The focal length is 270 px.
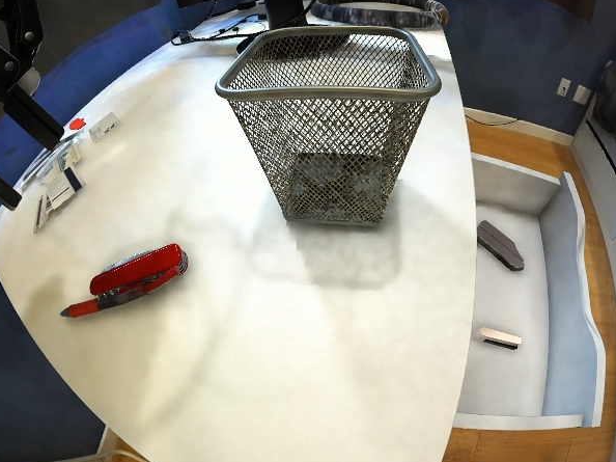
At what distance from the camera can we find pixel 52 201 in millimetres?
244

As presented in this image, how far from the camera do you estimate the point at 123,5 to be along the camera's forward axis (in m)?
0.354

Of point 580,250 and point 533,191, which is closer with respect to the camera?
point 580,250

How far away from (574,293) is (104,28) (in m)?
0.941

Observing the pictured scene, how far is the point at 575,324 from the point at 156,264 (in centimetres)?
41.3

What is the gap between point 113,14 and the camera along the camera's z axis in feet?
1.173

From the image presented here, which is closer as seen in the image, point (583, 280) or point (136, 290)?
point (136, 290)

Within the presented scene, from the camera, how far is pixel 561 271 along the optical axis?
9.58 inches

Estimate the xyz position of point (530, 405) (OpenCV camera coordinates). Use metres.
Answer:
(0.257, 0.200, 0.197)

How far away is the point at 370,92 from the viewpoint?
0.089 meters

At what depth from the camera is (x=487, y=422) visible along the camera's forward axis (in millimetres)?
151

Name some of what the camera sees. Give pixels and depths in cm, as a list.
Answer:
- dark streaked ring [351,16]: 44.2 cm
- red pocket knife [141,268]: 17.0 cm
- folding knife [501,342]: 23.8 cm
- metal multitool [499,239]: 30.6 cm

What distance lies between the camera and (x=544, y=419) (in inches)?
5.34

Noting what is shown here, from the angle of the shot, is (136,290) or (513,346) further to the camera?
(513,346)

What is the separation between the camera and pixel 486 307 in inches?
10.74

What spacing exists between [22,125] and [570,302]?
1.592 feet

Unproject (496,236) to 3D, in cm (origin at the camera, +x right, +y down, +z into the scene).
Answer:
(25.2, 0.7, 30.9)

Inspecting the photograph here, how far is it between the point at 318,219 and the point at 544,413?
0.344 meters
